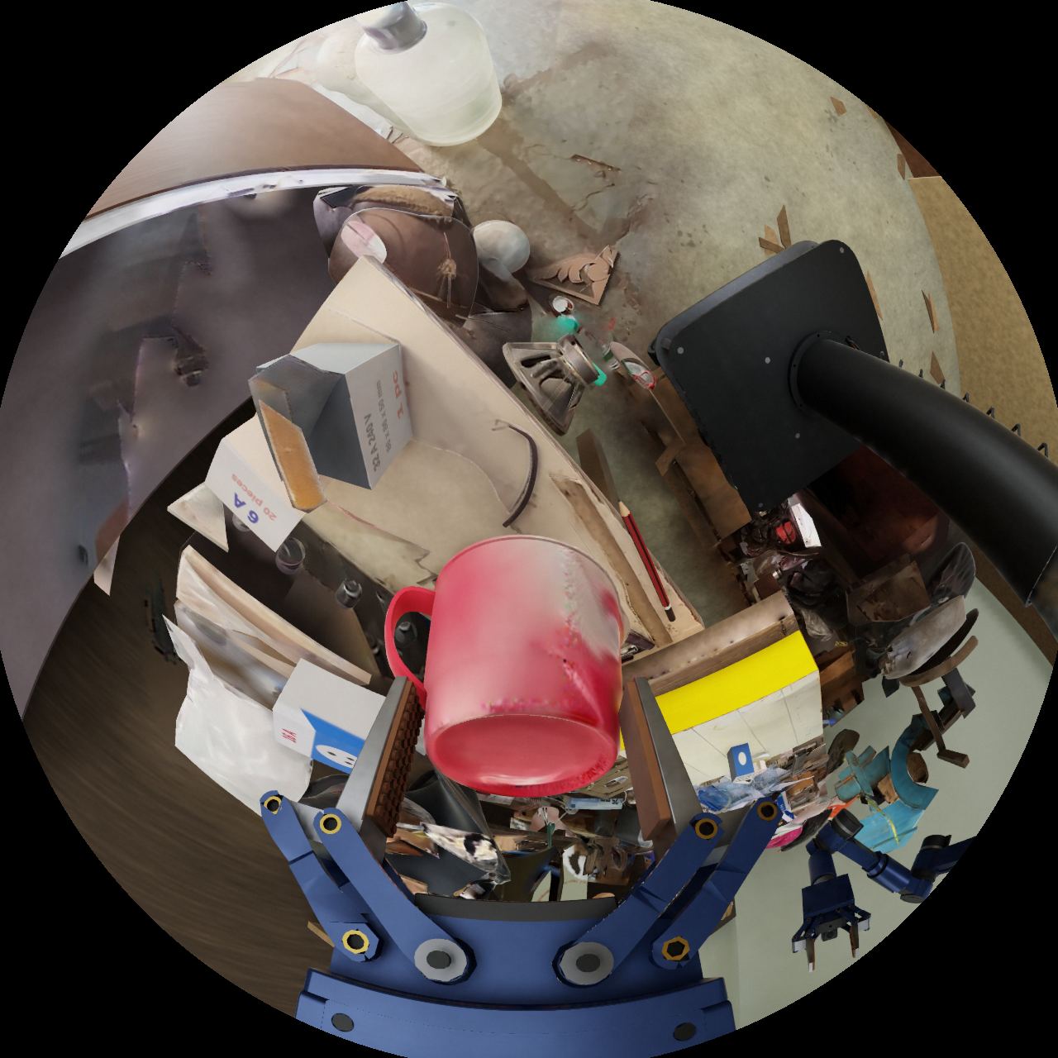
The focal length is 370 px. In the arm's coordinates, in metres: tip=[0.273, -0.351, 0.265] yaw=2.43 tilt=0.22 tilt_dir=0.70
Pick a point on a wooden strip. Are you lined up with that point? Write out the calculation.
Wooden strip: pixel (571, 489)
Spot straight below the gripper: (533, 472)
Offset right in the picture ≈ 0.028 m
Offset up in the picture ≈ -0.013 m
Picture right, in the arm's axes = (cos(yaw), sin(yaw)) = (cos(2.43), sin(2.43)) = (-0.757, 0.653)
Picture up, in the arm's axes = (-sin(yaw), cos(yaw)) = (-0.653, -0.757)
Move = offset right * picture right + offset up * picture up = 0.028 * (-0.757, 0.653) + (-0.013) * (-0.653, -0.757) = (-0.013, 0.028) m
Goal = tip + move = (0.273, -0.351) + (-0.013, 0.028) = (0.260, -0.323) m
Distance to move = sqrt((-0.013)^2 + 0.028^2) = 0.031 m
Lined up (within 0.02 m)? 0.031 >= 0.02, so no
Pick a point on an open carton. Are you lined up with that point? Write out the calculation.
Open carton: pixel (356, 417)
Spot straight below the gripper: (533, 472)
Offset right in the picture ≈ -0.089 m
Offset up in the picture ≈ 0.071 m
Picture right, in the arm's axes = (cos(yaw), sin(yaw)) = (cos(2.43), sin(2.43)) = (-0.757, 0.653)
Picture up, in the arm's axes = (-sin(yaw), cos(yaw)) = (-0.653, -0.757)
Move = offset right * picture right + offset up * picture up = -0.089 * (-0.757, 0.653) + 0.071 * (-0.653, -0.757) = (0.021, -0.112) m
Goal = tip + move = (0.273, -0.351) + (0.021, -0.112) = (0.294, -0.463) m
Distance to move = sqrt(0.021^2 + (-0.112)^2) = 0.114 m
Lined up (within 0.02 m)? 0.114 >= 0.02, so no
